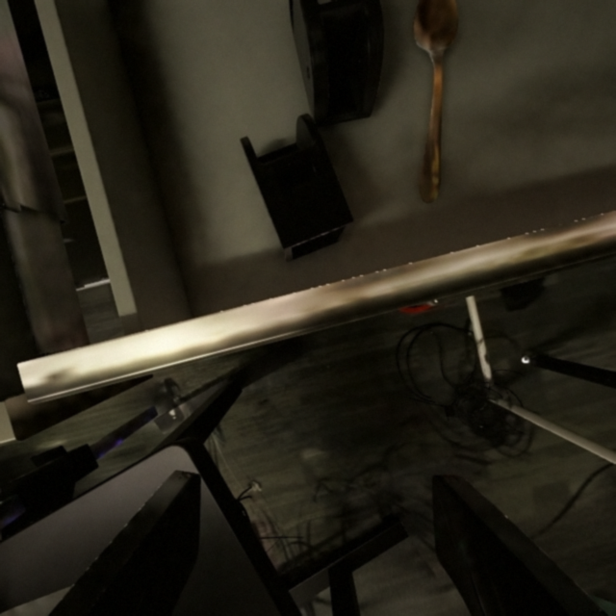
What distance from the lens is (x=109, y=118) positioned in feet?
0.442

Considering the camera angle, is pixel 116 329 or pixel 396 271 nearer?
pixel 396 271

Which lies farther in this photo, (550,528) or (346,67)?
(550,528)

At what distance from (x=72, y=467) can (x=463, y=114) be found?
0.469 m

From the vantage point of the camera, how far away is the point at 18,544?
0.144 metres

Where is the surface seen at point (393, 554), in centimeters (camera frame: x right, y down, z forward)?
(37.0, 107.3, 98.3)

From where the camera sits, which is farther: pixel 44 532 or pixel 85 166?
pixel 44 532

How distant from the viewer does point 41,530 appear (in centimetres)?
14.5

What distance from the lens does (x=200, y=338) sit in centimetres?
9.6

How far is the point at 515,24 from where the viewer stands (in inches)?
6.98

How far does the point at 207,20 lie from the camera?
0.171m

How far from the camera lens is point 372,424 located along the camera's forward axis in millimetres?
974

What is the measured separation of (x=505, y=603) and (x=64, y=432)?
1.462 meters

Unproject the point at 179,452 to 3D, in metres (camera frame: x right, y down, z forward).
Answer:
(-0.084, 0.094, 0.147)

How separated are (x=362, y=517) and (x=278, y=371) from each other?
732 millimetres

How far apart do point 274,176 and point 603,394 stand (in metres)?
1.649

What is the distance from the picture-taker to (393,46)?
0.175m
